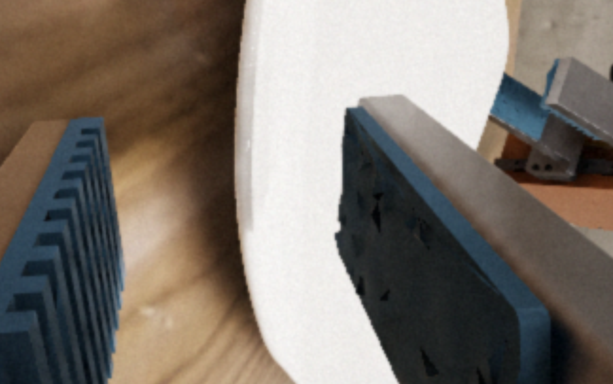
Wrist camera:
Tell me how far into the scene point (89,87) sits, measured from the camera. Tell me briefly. About 8.7 cm.
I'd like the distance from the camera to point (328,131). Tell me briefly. I'd estimate 15.4 cm.
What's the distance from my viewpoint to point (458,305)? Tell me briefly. It's about 4.6 cm away.
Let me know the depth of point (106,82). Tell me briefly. It's 9.0 cm away.
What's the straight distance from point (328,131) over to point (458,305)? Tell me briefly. It's about 11.1 cm.
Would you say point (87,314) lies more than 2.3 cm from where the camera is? Yes.
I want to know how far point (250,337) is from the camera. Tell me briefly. Somewhere near 15.6 cm.
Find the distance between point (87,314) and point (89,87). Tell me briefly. Roughly 4.7 cm.
